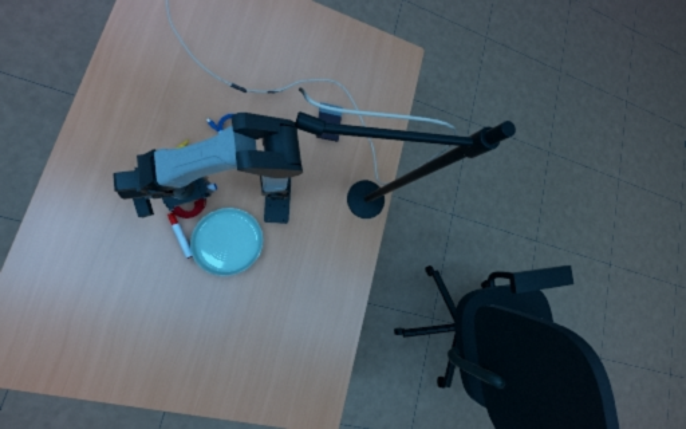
Input: Tell me how far into the scene the turquoise dish near (216, 233) sits, measured from the camera. (in feet) A rough figure will do. Spell it out.
Output: Three feet.
Input: depth of pixel (485, 233)
(in feet) A rough figure will do. Spell it out.
Output: Six feet.
Input: Depth estimate for pixel (465, 220), please. (in feet) A rough figure will do. Spell it out.
Output: Six feet.
Input: How far does pixel (97, 275) sit from the turquoise dish near (216, 233)? (in feet) A rough figure will do. Spell it out.
Output: One foot.
Input: Please report the distance between the lens and pixel (2, 162). (in feet) A rough figure will do. Spell it out.
Output: Five feet.
